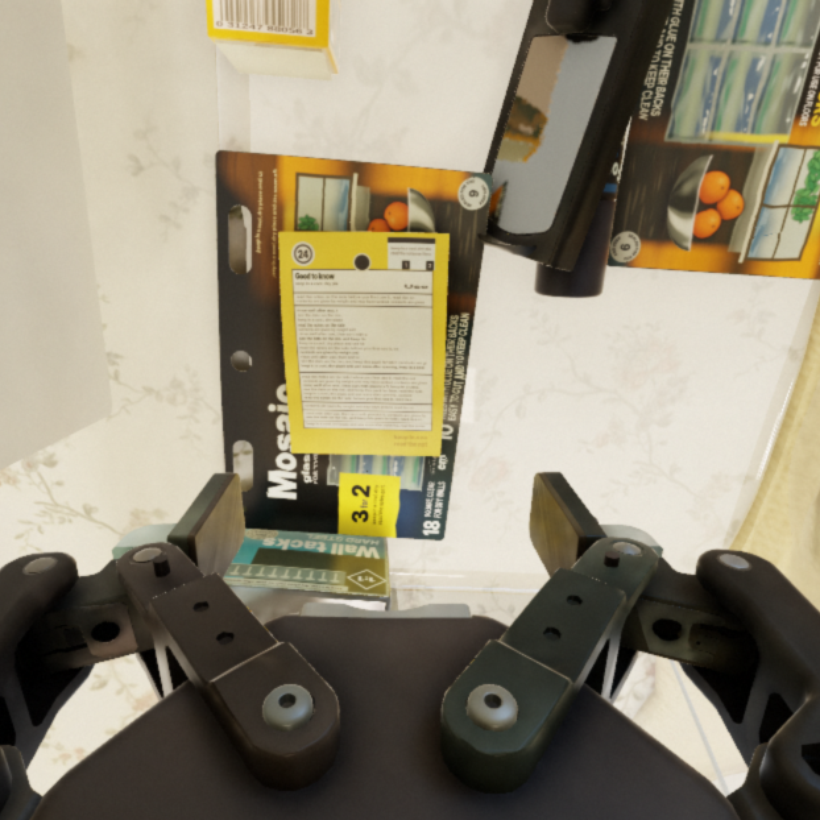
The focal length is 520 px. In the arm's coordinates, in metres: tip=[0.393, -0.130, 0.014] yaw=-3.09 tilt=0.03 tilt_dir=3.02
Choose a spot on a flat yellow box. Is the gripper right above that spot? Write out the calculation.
Flat yellow box: at (347, 282)
Where the gripper would land: (381, 391)
Error right in the image ≈ -0.015 m
Error up in the image ≈ 0.053 m
Image right, in the arm's axes = (cos(yaw), sin(yaw)) = (cos(-3.09), sin(-3.09)) = (-0.999, -0.052)
Image up, in the arm's axes = (-sin(yaw), cos(yaw)) = (0.052, -0.999)
Move = error right × image right + error up × image up = -0.015 × (-0.999, -0.052) + 0.053 × (0.052, -0.999) = (0.018, -0.052) m
New position = tip + move = (0.393, -0.130) + (0.018, -0.052) = (0.411, -0.182) m
Length of the move = √(0.018² + (-0.052)²) = 0.055 m
Lined up (within 0.02 m)? 0.055 ≥ 0.02, so no
